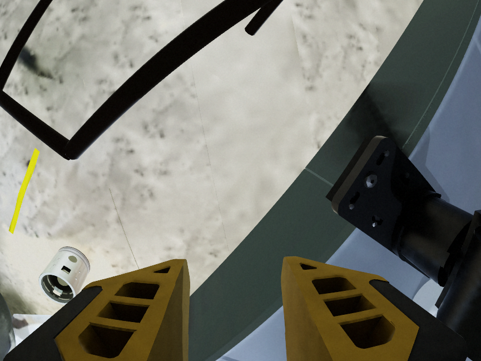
* **fingertip offset to the hollow cylinder:** 22 centimetres to the left, 18 centimetres down, 13 centimetres forward.
* **end effector lateral offset to the yellow strip:** 31 centimetres to the left.
* **fingers to the yellow strip forward along the gripper's axis:** 20 centimetres.
* **left-right and up-down from the tool axis to the spot at pixel <97, 134>:** 9 centimetres to the left, 2 centimetres up.
* **fingertips → the spot at pixel <458, 218>:** 18 centimetres.
